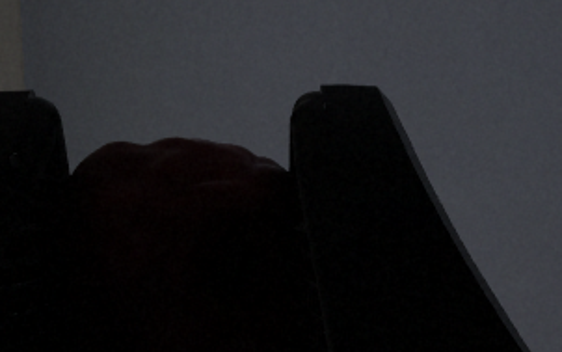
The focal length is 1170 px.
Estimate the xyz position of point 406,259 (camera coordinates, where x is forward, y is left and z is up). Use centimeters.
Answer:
(6.1, -0.6, -0.4)

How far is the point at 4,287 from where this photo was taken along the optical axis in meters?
0.066

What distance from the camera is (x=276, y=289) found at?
0.250 ft

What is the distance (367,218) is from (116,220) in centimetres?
1.8

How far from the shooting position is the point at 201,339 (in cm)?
7.0

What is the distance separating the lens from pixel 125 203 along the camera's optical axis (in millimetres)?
73

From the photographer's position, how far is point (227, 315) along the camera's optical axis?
2.91 inches

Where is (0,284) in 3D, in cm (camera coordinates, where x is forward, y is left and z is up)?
(6.4, 1.5, -0.6)

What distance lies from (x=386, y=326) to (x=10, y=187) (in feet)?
0.078

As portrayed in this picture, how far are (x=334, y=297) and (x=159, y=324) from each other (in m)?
0.015

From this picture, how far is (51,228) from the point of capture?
7.6cm

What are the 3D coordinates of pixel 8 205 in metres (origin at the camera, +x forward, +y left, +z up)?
(0.065, 0.015, -0.002)

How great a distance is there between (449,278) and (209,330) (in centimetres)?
1.8

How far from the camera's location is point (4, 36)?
1.034ft

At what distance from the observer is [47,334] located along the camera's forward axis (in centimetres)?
7.6

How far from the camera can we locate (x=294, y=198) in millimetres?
77
